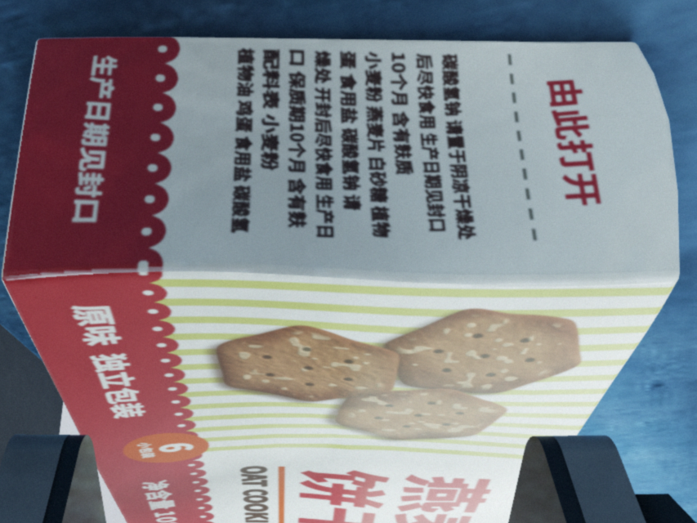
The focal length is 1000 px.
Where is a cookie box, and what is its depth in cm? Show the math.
Position in the image: (217, 246)
Edge pixels: (9, 295), (665, 302)
Size in pixels = sqrt((665 - 9)**2 + (302 - 295)**2) = 656 px
Actual size ~ 9.8 cm
Depth = focal length * actual size / size in pixels = 1000 * 9.8 / 656 = 14.9 cm
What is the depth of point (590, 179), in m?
0.152
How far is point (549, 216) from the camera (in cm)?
14.9
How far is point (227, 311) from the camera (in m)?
0.155
